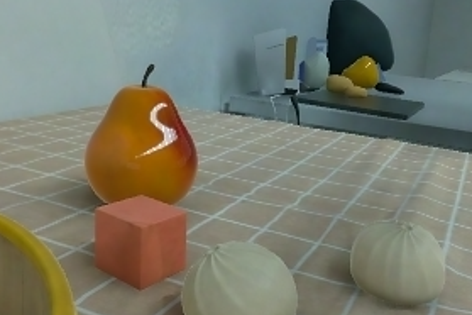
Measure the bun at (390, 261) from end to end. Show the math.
True size ≈ 4.9 cm
Opposite edges: (350, 261), (444, 261)
Apparent size = 444 − 350 = 94 px
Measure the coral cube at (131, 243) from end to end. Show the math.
True size ≈ 4.9 cm
Opposite edges: (95, 243), (186, 243)
Apparent size = 186 − 95 = 91 px
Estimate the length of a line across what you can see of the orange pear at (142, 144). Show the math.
True size ≈ 7.6 cm
Opposite edges: (86, 174), (184, 123)
Apparent size = √((184 − 86)² + (174 − 123)²) = 110 px
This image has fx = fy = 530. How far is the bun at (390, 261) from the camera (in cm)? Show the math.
Distance = focal length × true size / apparent size = 530 × 4.9 / 94 = 27.6 cm
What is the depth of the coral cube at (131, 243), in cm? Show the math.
Distance = focal length × true size / apparent size = 530 × 4.9 / 91 = 28.5 cm
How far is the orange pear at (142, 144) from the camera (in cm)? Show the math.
Distance = focal length × true size / apparent size = 530 × 7.6 / 110 = 36.6 cm
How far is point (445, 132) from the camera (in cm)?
98.2
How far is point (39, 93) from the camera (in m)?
0.69
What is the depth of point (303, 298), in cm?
27.6
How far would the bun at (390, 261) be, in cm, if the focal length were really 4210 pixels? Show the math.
Distance = focal length × true size / apparent size = 4210 × 4.9 / 94 = 219.5 cm
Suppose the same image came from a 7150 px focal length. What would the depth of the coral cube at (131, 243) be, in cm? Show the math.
Distance = focal length × true size / apparent size = 7150 × 4.9 / 91 = 385.0 cm
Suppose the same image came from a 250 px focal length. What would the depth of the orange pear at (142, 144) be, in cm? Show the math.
Distance = focal length × true size / apparent size = 250 × 7.6 / 110 = 17.3 cm
